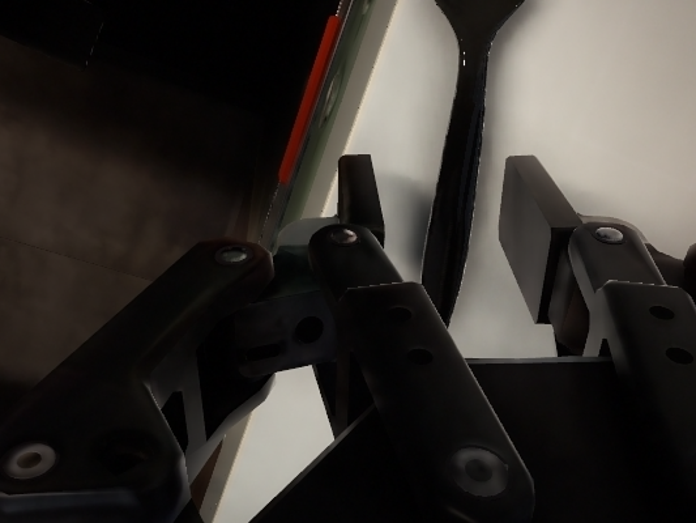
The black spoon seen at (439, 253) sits 18.9 centimeters from the camera.
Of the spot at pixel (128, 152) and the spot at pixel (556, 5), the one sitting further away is the spot at pixel (128, 152).
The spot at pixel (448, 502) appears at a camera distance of 7.1 centimeters.
